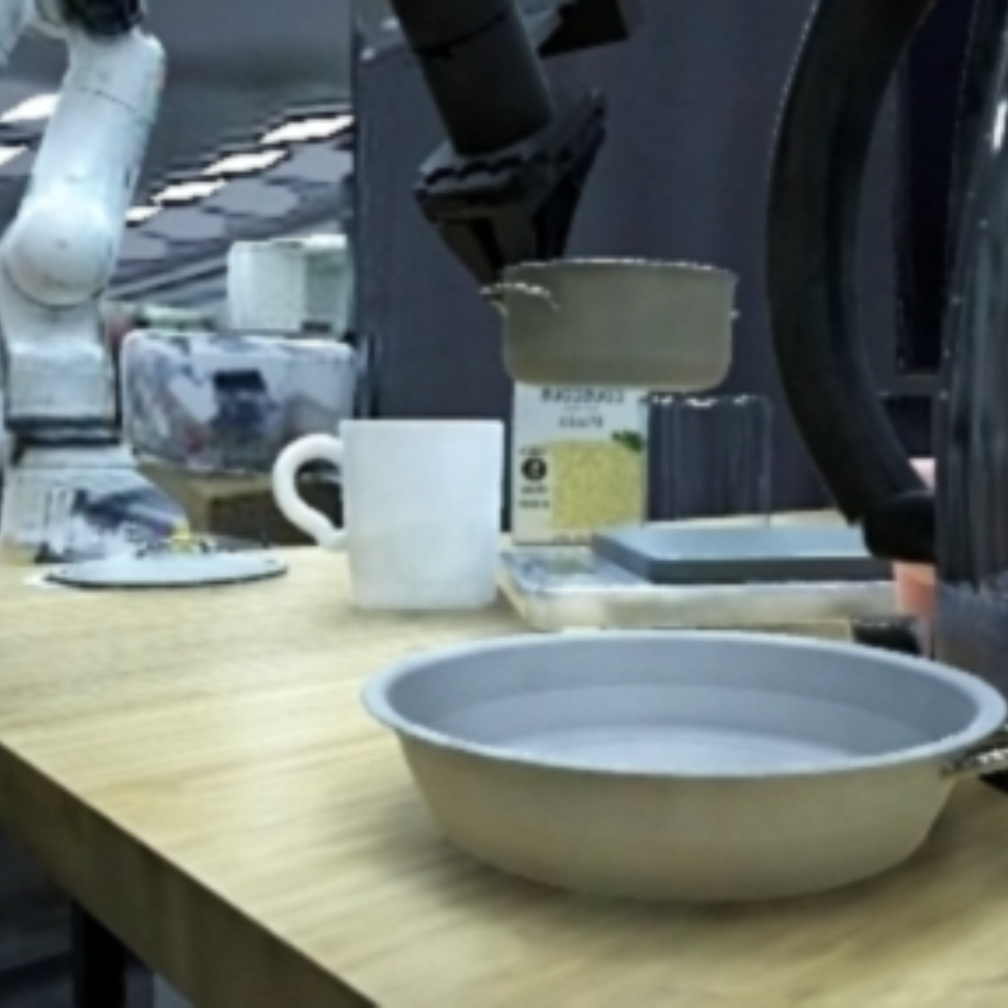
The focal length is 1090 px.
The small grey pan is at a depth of 0.263 metres.
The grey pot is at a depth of 0.498 metres.
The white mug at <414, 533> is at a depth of 0.460 metres.
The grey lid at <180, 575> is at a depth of 0.553 metres.
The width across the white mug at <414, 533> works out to 0.091 metres.
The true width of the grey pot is 0.059 metres.
